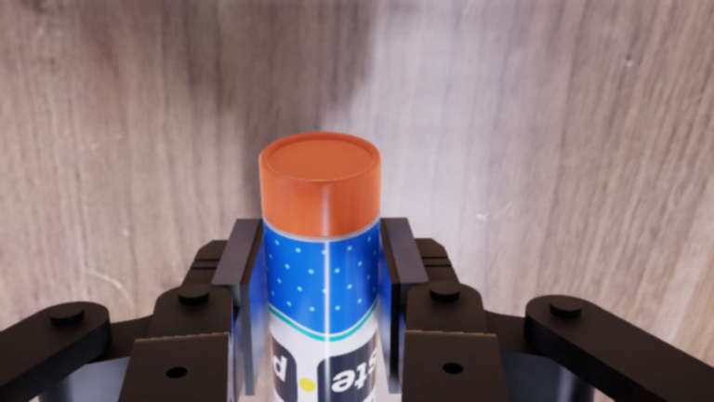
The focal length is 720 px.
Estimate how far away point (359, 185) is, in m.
0.133
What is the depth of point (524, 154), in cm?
22.0
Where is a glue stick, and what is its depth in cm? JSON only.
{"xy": [328, 339], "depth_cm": 14.7}
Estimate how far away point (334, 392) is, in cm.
15.4
